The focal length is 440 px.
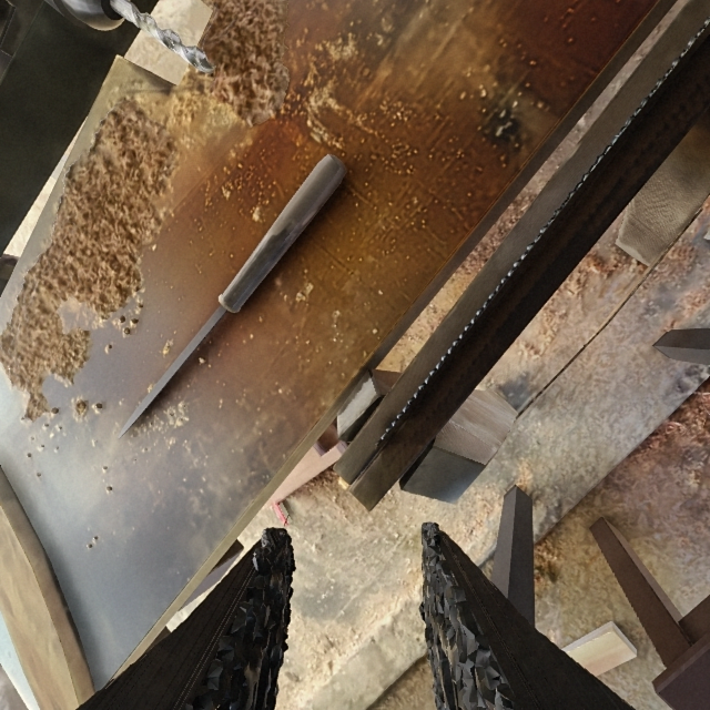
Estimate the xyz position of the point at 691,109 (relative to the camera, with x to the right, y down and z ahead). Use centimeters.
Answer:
(15.2, -11.1, 20.1)

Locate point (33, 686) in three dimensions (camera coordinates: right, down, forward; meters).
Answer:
(-0.271, 0.280, 0.375)

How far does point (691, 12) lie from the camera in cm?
20.5

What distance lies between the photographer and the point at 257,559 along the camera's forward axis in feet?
0.237

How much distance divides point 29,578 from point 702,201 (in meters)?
0.889

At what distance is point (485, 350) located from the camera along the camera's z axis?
0.228 metres

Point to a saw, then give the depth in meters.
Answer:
(641, 110), 0.199 meters

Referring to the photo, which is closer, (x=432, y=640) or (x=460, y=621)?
(x=460, y=621)

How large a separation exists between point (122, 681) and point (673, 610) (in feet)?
2.568

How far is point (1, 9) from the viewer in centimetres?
38.9

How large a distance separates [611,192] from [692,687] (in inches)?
21.49

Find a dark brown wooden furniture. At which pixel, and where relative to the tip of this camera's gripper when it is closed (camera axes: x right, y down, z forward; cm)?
(689,640), offset (38.3, 28.5, 41.4)

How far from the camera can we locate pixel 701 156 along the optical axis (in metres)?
0.546

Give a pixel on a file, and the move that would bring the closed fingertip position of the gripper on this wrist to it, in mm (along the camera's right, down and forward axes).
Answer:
(323, 185), offset (-19, -141, 168)

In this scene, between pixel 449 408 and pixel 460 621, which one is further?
pixel 449 408

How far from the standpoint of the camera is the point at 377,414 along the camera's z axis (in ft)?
0.807

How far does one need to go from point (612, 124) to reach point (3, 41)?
500mm

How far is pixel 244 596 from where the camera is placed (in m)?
0.065

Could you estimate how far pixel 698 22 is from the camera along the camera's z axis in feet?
0.669

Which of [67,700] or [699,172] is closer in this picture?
[67,700]
